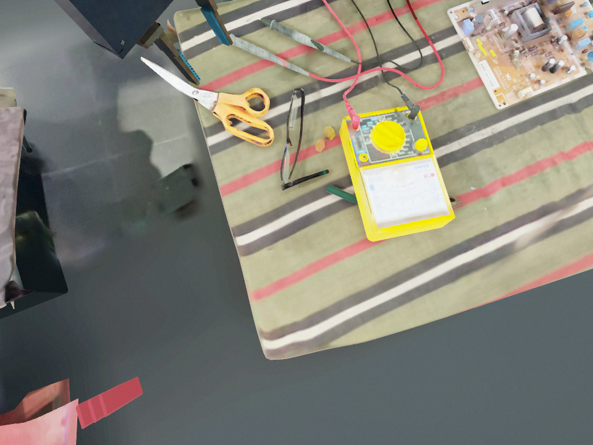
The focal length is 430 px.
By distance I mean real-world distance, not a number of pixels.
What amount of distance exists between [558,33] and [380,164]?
1.124 feet

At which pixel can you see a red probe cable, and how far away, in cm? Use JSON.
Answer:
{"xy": [432, 45], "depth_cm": 59.0}

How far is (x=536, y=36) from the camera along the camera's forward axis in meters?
0.589

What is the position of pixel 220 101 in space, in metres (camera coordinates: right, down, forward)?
(-0.100, -0.160, 0.566)

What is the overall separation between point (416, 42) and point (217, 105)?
28.6cm

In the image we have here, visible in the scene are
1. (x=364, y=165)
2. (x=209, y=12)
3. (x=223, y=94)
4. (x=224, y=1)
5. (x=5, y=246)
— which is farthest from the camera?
(x=224, y=1)

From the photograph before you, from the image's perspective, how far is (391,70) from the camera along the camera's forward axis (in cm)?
57.6

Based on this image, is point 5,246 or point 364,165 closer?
point 364,165

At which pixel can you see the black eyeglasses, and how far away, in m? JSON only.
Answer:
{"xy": [293, 115], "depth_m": 0.560}

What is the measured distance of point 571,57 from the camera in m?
0.590

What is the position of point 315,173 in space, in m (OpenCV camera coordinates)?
(0.025, -0.062, 0.546)

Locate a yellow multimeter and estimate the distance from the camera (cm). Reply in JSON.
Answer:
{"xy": [402, 190], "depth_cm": 50.4}

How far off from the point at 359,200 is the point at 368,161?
48 millimetres

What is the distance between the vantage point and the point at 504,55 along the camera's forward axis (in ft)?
1.935

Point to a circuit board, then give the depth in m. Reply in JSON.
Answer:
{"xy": [523, 68], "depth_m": 0.587}

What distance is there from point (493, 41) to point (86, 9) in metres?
0.514

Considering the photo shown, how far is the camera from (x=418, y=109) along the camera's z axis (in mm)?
513

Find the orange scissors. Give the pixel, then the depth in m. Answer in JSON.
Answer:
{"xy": [217, 102], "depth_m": 0.569}

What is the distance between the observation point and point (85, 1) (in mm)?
343

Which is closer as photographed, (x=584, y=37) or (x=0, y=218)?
(x=584, y=37)

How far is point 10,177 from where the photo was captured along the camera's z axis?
0.957 meters

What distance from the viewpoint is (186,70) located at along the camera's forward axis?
0.468 metres

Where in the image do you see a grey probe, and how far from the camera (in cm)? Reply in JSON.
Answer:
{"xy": [278, 28], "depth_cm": 58.5}
